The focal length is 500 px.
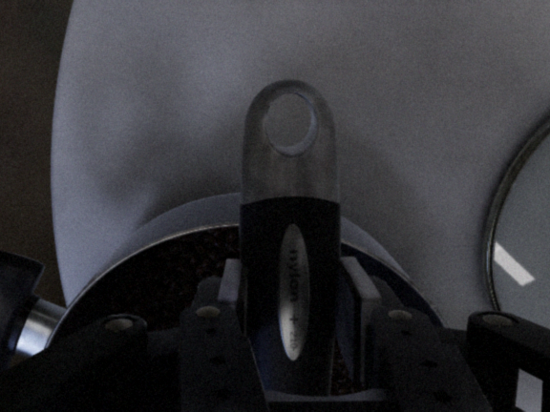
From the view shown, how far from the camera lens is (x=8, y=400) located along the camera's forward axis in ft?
0.24

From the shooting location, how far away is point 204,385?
7.2 cm

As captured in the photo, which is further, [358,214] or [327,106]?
[358,214]

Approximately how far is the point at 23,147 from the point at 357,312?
109.5 centimetres

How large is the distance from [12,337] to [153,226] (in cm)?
9.5

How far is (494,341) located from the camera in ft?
0.32

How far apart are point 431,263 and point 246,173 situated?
0.887 ft

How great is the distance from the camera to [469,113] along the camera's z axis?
0.35 meters

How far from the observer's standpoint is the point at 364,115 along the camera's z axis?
34.5 cm

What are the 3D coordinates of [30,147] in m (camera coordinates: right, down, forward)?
(-0.524, -0.126, 1.050)

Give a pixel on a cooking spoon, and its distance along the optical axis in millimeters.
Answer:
(285, 279), 136 millimeters

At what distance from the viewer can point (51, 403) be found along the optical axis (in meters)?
0.08

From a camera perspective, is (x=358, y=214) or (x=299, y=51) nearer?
(x=299, y=51)

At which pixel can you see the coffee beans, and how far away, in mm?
(214, 244), 355 mm

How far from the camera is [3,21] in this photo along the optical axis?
98.5cm

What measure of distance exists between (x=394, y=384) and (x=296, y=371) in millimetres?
71

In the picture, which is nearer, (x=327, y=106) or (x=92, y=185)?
(x=327, y=106)

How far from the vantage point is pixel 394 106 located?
0.34 metres

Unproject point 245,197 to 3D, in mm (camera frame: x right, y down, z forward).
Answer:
(-8, -2, 140)
